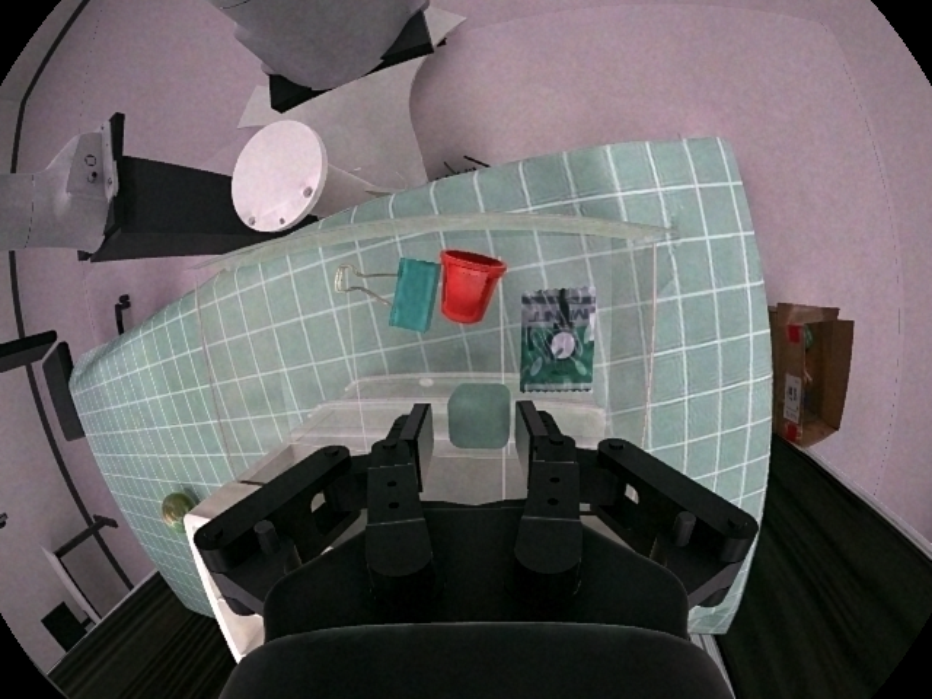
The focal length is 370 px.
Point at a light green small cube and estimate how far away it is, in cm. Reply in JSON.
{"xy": [482, 409], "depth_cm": 16.0}
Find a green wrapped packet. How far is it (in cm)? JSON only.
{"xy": [568, 315], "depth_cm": 16.4}
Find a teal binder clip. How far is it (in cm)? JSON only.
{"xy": [411, 316], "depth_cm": 17.4}
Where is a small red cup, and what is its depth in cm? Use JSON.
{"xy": [479, 271], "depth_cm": 14.6}
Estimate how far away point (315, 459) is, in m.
0.104
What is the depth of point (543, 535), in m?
0.061
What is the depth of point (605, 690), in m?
0.019
